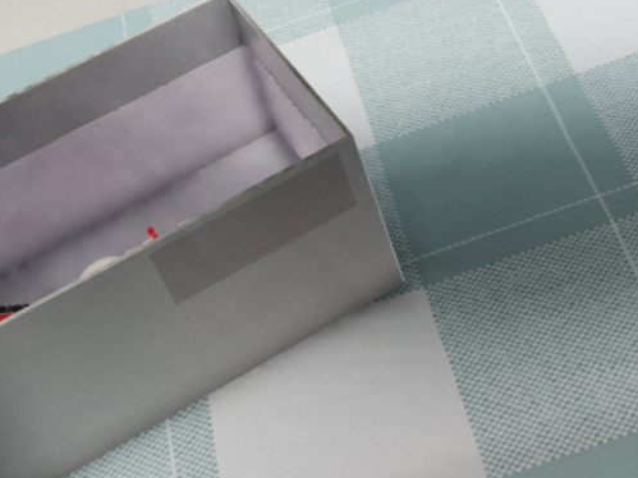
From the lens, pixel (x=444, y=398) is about 0.38 m away.
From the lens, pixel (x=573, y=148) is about 0.43 m away.
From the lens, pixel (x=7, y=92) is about 0.55 m away.
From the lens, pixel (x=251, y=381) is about 0.40 m away.
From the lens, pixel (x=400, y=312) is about 0.40 m away.
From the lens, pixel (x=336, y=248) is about 0.39 m away.
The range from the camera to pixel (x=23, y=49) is 0.57 m.
